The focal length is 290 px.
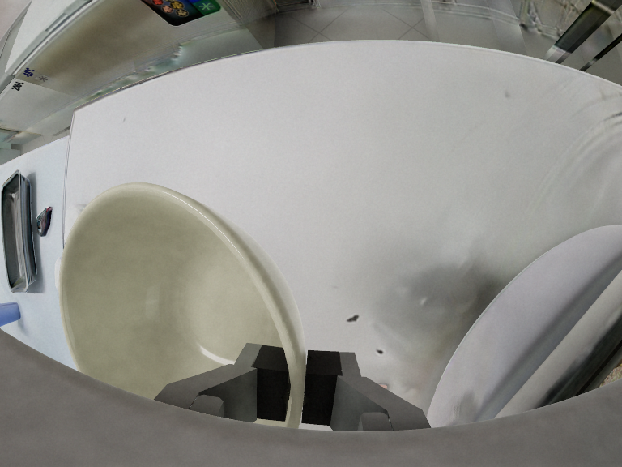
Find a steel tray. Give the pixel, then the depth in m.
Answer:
[17, 272], 0.523 m

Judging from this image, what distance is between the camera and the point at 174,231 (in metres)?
0.116

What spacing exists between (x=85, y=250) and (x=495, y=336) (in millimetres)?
287

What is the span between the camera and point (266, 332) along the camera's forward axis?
0.123 metres

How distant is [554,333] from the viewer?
5.48 inches

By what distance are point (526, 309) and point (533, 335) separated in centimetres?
3.6

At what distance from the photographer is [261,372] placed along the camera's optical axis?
0.069m

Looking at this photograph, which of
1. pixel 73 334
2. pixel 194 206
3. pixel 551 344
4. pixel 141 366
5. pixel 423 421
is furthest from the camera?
pixel 551 344

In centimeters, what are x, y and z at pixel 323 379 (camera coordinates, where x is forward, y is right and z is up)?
(6.8, 0.3, -3.8)

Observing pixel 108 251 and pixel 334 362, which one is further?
pixel 108 251

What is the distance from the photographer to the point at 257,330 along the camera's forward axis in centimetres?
12.6

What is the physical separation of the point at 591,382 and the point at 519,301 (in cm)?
13.3

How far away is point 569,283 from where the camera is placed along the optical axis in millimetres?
160

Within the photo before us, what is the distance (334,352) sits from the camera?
82mm

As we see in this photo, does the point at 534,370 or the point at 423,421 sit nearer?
the point at 423,421

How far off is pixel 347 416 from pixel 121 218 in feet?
0.333

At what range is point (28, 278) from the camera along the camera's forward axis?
0.461 meters

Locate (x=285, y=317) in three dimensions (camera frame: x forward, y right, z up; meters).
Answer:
(0.066, -0.006, -0.020)
